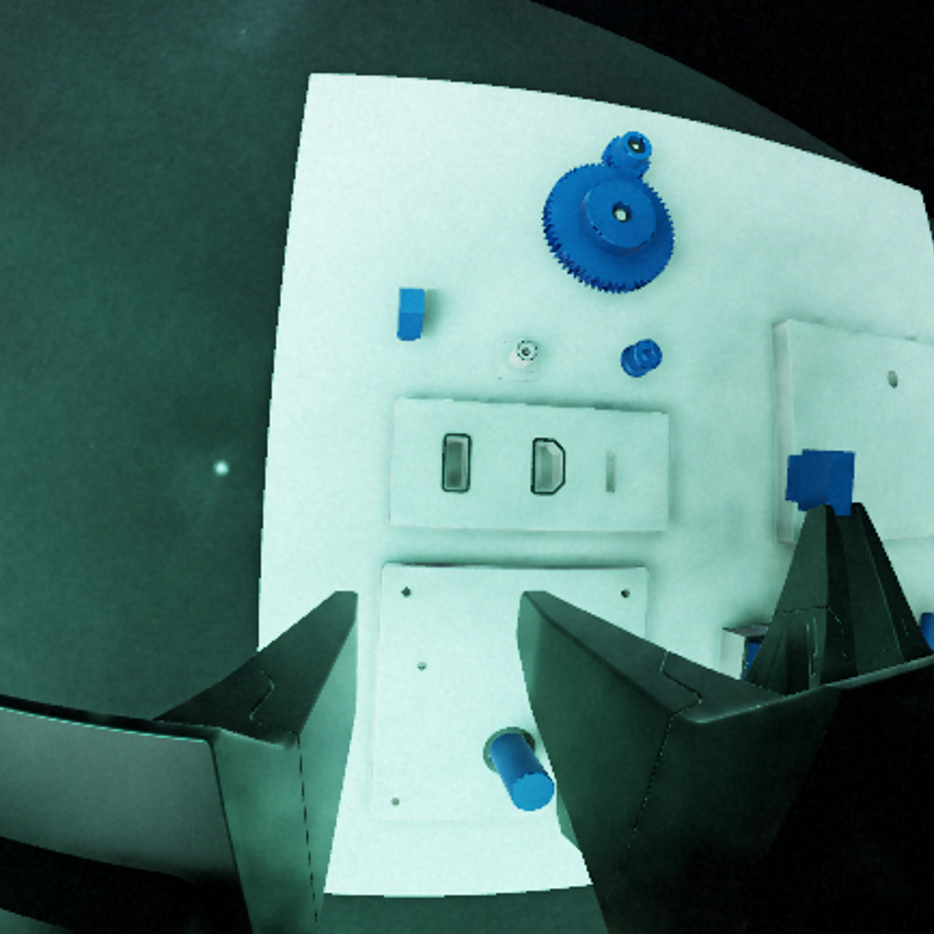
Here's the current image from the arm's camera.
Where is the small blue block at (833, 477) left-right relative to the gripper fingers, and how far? 13.5 cm right.
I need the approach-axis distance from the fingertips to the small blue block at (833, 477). ~5.6 cm.
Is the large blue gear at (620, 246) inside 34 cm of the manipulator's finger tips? Yes.
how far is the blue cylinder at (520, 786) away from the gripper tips ~12.5 cm.
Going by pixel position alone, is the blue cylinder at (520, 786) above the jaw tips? No.
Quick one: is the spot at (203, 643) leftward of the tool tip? Yes.
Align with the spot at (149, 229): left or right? Left.
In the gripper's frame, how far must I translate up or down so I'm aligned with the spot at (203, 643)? 8.4 cm down.
